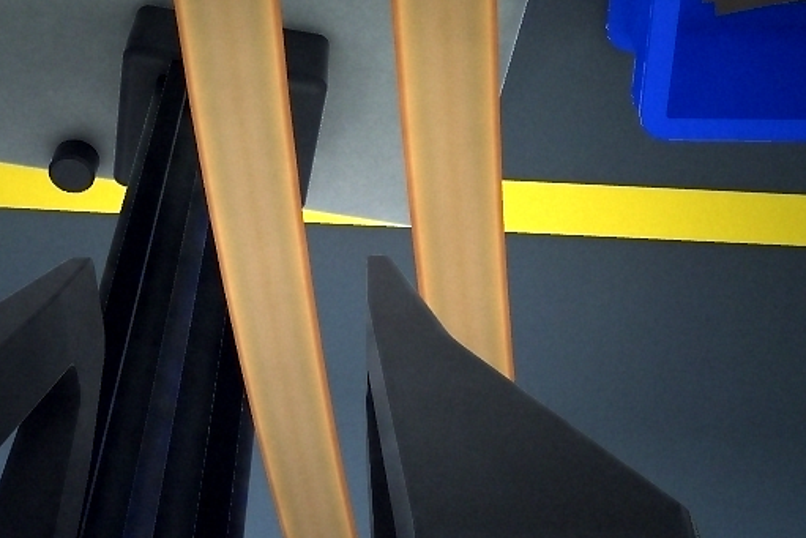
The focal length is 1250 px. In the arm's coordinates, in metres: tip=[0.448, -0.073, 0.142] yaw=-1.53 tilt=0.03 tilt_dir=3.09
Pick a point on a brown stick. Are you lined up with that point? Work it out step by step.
Brown stick: pixel (261, 267)
Spot straight below the gripper: (269, 37)
Gap right in the image ≈ -0.004 m
Gap up in the image ≈ -0.052 m
Image right, in the arm's axes = (cos(yaw), sin(yaw)) = (cos(-1.53), sin(-1.53)) = (0.041, -0.999)
Image up, in the arm's axes = (-sin(yaw), cos(yaw)) = (0.999, 0.041)
Move = gap right × image right + gap up × image up = -0.004 × (0.041, -0.999) + (-0.052) × (0.999, 0.041) = (-0.052, 0.002) m
New position = tip + move = (0.448, -0.073) + (-0.052, 0.002) = (0.396, -0.071) m
Length of the move = √((-0.052)² + 0.002²) = 0.052 m
Lined up (within 0.02 m)? 0.052 ≥ 0.02, so no
